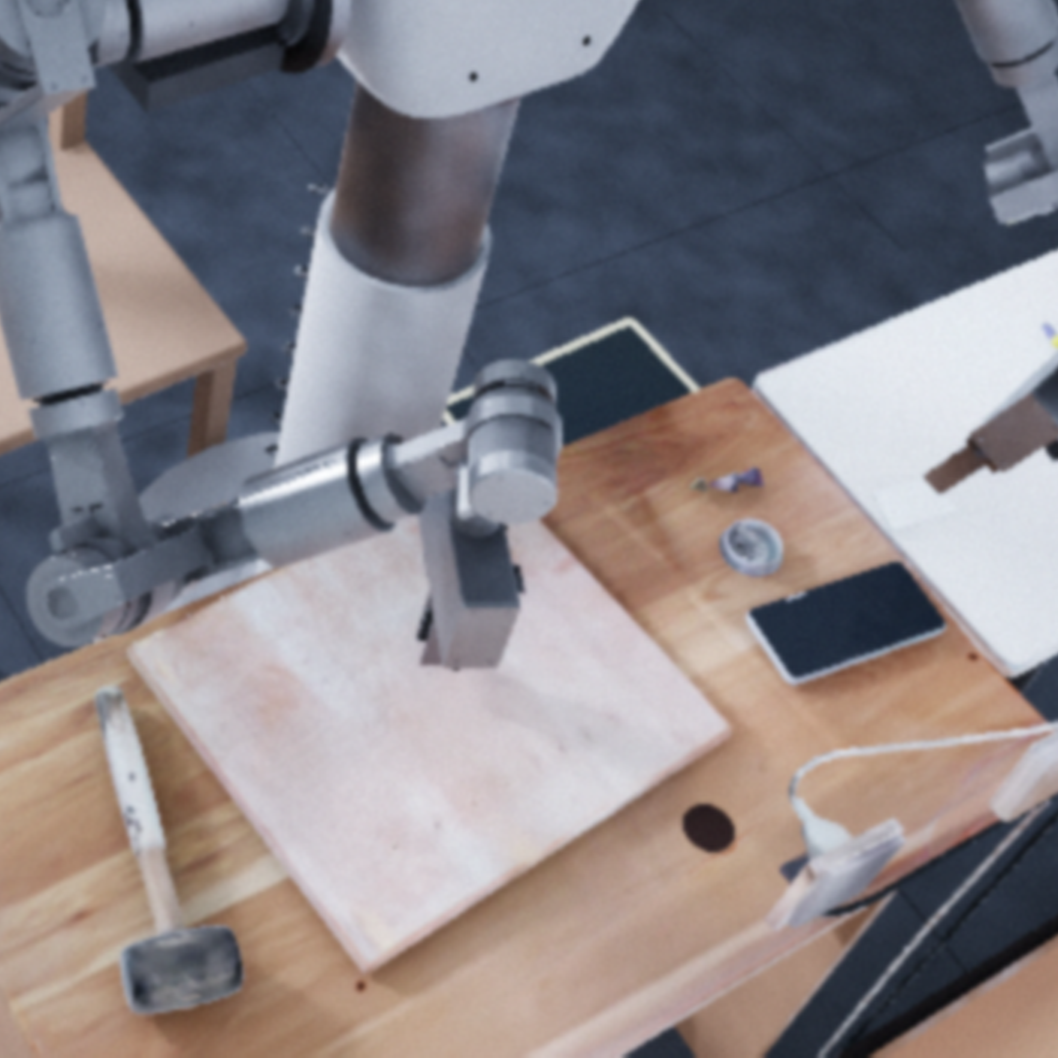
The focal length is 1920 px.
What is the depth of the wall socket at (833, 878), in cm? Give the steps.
Real size ~ 11.0 cm
Opposite edges: (771, 909), (906, 842)
Size in the image = sqrt((906 - 771)**2 + (909 - 842)**2) = 151 px
Depth = focal length * real size / size in the image = 1920 * 11.0 / 151 = 139.9 cm
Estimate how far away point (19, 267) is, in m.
1.348
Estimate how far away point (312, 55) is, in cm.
138.8
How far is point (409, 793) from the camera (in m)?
1.525
